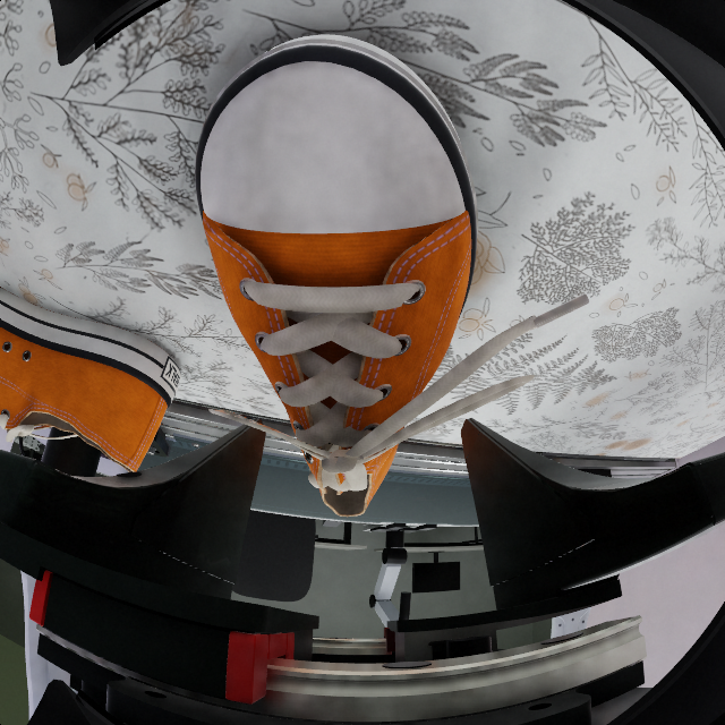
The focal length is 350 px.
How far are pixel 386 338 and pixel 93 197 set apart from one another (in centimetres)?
13.4

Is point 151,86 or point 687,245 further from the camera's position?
point 687,245

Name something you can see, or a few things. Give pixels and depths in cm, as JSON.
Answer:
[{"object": "orange shoe", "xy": [341, 267], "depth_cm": 9.0}]

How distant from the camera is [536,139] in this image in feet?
0.288

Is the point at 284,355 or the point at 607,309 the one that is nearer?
the point at 284,355

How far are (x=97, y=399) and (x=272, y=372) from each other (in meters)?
0.131

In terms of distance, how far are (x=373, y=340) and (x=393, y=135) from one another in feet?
0.176

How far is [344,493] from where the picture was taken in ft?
0.768

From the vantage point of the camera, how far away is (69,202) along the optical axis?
0.343ft

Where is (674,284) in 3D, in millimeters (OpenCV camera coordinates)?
(161, -40, 128)

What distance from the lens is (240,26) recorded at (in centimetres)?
6.1

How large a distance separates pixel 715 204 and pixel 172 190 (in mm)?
224

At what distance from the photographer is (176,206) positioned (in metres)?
0.115

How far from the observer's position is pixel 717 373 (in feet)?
0.637

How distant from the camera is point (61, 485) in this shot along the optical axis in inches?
1.60

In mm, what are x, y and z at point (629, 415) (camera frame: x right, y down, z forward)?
(249, 49, 261)

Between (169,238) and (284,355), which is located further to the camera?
(169,238)

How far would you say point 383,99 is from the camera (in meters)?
0.057
